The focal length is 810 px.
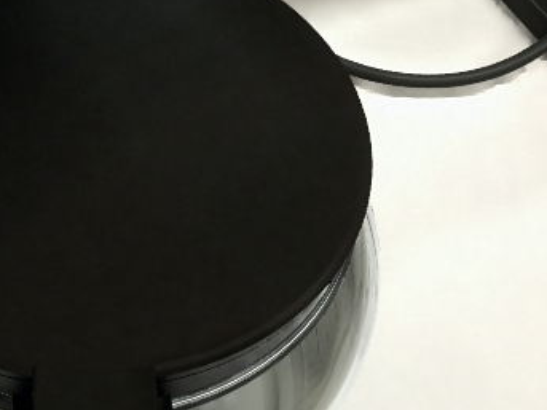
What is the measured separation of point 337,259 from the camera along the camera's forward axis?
6.35 inches

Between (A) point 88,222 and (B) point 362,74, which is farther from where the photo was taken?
(B) point 362,74

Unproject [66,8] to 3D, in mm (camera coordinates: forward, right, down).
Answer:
(181, -47, -45)

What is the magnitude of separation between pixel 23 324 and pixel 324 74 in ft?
0.289

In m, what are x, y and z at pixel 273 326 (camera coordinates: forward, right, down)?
(0.151, -0.001, 0.022)

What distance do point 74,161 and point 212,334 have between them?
1.73 inches

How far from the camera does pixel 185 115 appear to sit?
17.1 centimetres

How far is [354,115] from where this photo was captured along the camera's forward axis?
182 mm

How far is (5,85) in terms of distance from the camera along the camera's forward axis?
0.165 meters

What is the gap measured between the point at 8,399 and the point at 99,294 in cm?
2.7

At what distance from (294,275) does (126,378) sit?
0.037 metres

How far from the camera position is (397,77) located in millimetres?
434

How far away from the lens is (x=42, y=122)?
0.531ft

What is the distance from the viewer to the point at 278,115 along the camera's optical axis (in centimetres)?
17.7

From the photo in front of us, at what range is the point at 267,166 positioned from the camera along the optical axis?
0.552ft

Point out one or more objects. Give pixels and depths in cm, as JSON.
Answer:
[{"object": "glass coffee pot", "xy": [160, 211], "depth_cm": 15.6}]
